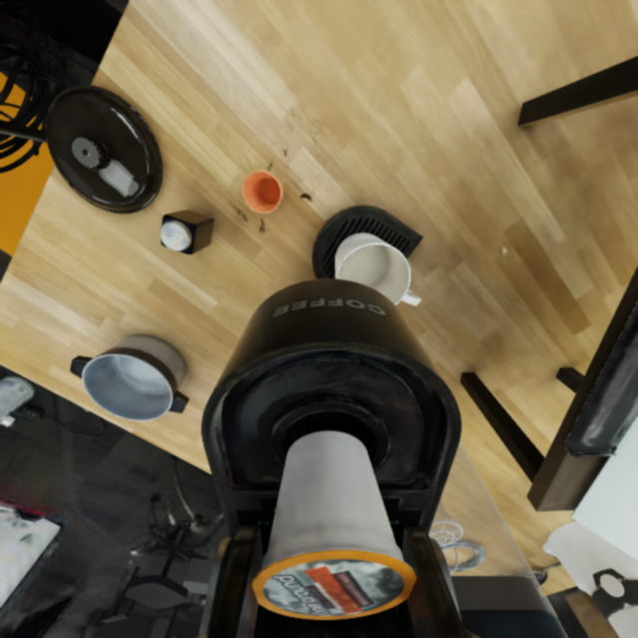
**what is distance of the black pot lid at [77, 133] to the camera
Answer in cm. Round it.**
About 28 centimetres

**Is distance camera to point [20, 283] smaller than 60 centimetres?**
Yes

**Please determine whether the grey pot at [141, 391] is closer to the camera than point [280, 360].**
No

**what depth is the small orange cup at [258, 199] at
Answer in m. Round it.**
About 0.32 metres

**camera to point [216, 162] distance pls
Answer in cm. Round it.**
About 31 centimetres

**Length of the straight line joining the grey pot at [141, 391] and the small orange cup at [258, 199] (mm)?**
About 376 millimetres

